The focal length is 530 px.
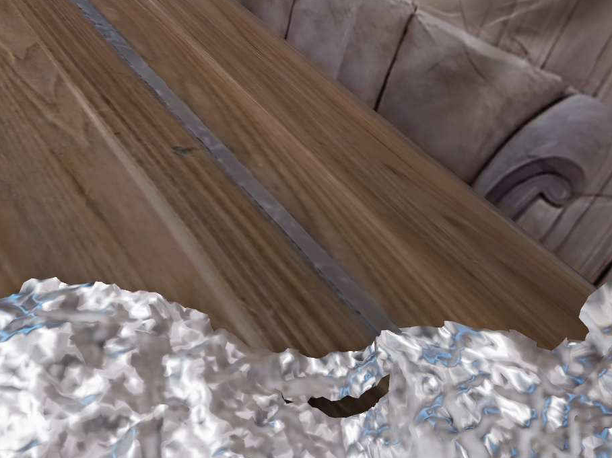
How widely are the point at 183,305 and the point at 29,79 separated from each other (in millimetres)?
250

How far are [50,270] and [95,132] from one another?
0.481 feet

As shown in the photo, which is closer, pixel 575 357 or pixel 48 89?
pixel 575 357

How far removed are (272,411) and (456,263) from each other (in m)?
0.230

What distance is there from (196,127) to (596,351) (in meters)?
0.347

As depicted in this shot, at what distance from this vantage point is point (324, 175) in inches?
18.04

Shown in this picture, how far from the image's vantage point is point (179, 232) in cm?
33.0

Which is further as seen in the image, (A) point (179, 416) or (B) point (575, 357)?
(A) point (179, 416)

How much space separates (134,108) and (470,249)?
0.302 m

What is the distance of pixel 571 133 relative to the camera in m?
0.499

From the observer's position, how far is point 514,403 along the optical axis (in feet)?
0.597

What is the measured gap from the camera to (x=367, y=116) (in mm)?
609

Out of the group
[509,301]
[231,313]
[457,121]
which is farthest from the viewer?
[457,121]

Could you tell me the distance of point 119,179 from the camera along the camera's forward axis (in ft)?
1.151

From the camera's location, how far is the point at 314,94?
1.984 ft

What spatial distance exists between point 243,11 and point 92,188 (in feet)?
1.725

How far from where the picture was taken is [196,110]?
1.537 ft

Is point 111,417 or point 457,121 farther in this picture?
point 457,121

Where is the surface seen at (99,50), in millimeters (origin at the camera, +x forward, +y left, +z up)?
(496, 194, 168)

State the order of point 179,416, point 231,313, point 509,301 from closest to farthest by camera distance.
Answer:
point 179,416
point 231,313
point 509,301

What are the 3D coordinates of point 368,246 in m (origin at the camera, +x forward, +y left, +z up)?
(0.394, -0.047, -0.013)

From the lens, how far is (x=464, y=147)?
0.578 meters

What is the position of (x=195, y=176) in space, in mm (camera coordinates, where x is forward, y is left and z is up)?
(386, 80, 38)
